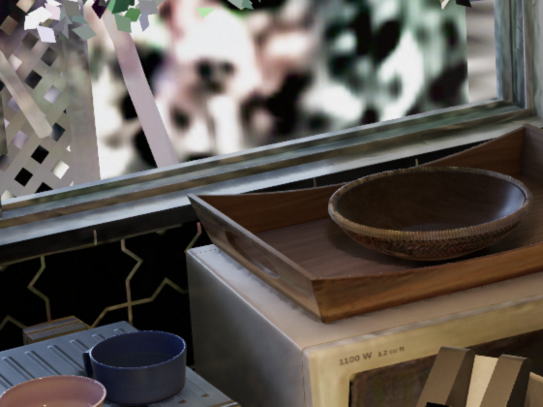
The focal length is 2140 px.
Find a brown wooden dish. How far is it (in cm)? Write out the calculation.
Location: (427, 223)
Endpoints: (329, 213), (526, 213)
Span in pixels = 526 - 329 = 197 px
Physical span: about 23.8 cm
Depth = focal length * physical span / span in pixels = 2140 * 23.8 / 197 = 258.5 cm
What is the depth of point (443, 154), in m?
2.938
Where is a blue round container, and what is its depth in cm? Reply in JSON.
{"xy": [162, 363], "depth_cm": 235.2}
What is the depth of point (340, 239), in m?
2.677
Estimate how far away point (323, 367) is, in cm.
236.3
